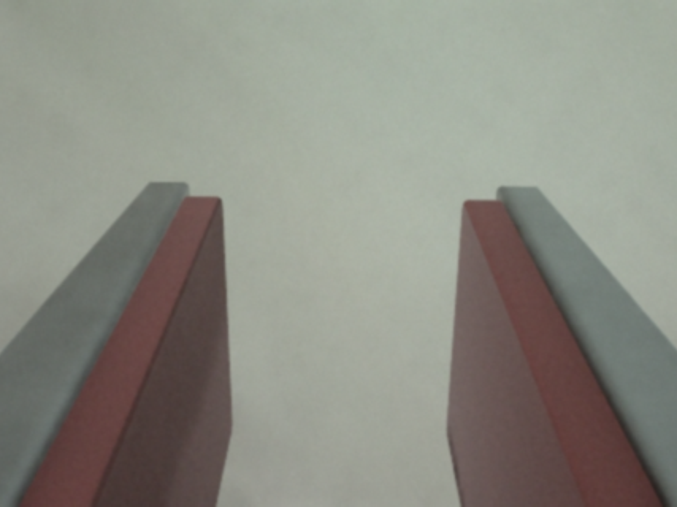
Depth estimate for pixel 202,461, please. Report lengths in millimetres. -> 61 millimeters or so.
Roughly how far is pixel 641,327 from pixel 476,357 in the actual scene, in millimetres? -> Just about 17 millimeters.
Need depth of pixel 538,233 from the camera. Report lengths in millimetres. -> Close to 60 millimeters.
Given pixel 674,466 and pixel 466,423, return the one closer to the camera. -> I'd say pixel 674,466.
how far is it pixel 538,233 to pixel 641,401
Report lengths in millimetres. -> It's about 22 millimeters.
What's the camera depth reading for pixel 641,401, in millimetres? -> Approximately 40 millimeters.
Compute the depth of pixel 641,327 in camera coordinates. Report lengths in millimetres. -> 47 millimeters or so.
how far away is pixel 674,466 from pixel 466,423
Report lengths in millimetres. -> roughly 31 millimeters
